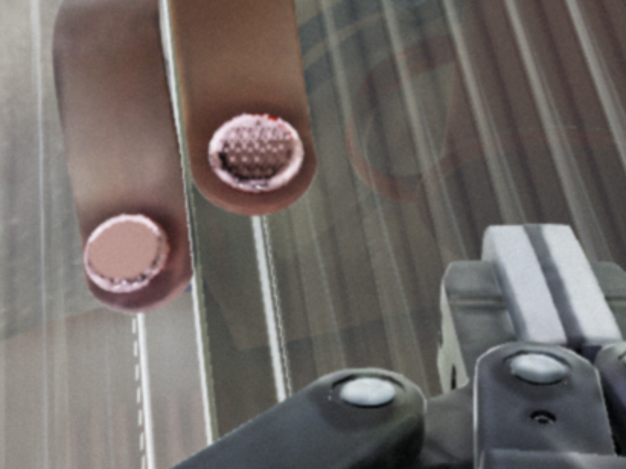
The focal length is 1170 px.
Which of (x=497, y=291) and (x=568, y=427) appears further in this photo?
(x=497, y=291)

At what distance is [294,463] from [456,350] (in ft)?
0.13

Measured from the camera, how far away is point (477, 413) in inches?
4.52

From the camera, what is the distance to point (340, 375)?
119mm

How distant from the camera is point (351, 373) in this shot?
0.393ft

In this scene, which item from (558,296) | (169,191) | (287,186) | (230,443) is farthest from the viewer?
(169,191)

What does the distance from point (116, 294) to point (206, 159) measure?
0.03 m

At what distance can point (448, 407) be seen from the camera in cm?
12.6

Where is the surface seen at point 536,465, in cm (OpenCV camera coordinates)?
(1.9, 1.9, 9.8)

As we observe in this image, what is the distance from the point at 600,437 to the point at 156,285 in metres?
0.11

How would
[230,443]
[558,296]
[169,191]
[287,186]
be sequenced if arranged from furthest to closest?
1. [169,191]
2. [287,186]
3. [558,296]
4. [230,443]

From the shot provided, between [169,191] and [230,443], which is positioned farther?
[169,191]

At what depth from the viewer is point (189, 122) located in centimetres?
19.2

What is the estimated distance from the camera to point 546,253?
152 mm

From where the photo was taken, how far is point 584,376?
120 millimetres

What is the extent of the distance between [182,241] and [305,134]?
0.03 metres

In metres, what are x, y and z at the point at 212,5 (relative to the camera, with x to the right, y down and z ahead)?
(-0.017, -0.038, 0.193)

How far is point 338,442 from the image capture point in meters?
0.11

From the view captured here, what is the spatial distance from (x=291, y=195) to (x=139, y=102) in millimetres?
43

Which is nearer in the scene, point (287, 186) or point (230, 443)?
point (230, 443)

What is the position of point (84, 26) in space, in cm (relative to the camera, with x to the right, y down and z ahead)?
(-4.3, -3.9, 22.0)

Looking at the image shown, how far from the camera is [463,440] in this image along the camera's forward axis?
0.393 feet
